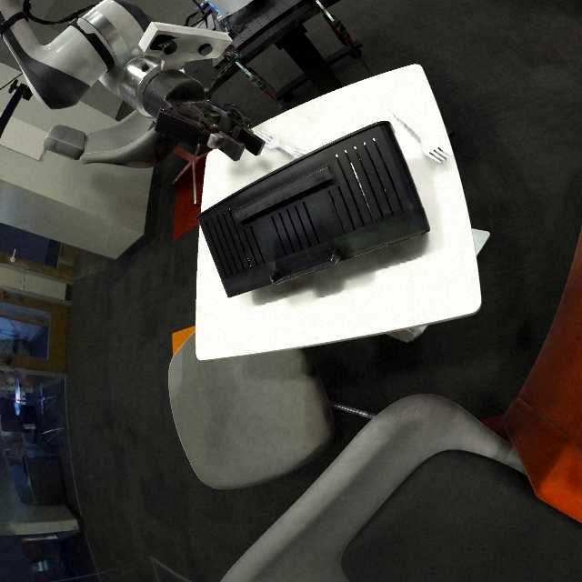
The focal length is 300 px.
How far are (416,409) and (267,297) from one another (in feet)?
0.954

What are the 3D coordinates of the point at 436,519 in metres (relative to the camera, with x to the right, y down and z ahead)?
(0.264, 0.413, 0.383)

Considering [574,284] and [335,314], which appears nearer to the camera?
[335,314]

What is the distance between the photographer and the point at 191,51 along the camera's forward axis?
289 mm

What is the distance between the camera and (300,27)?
477 millimetres

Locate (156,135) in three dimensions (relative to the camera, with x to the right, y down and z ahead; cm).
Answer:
(-64.7, -75.2, 120.6)

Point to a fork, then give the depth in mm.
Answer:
(427,145), 309 mm

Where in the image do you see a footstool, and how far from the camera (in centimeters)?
(225, 437), 71.4 centimeters

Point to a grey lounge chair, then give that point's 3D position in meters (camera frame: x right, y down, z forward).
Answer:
(110, 146), at (-1.031, -0.823, 1.353)

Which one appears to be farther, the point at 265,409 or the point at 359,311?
the point at 265,409

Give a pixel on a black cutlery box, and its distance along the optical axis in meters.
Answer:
[312, 195], 0.286 meters

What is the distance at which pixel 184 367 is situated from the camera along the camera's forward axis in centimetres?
86.3

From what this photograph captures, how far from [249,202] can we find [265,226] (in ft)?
0.112

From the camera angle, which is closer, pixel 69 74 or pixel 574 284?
pixel 69 74

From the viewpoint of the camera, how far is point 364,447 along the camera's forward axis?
0.419 m

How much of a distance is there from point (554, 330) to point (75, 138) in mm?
2189

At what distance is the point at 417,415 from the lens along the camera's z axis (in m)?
0.416

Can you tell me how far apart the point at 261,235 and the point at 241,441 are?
22.96 inches

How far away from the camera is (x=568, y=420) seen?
225mm

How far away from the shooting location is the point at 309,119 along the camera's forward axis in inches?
17.12

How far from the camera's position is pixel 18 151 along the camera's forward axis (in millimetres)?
1129
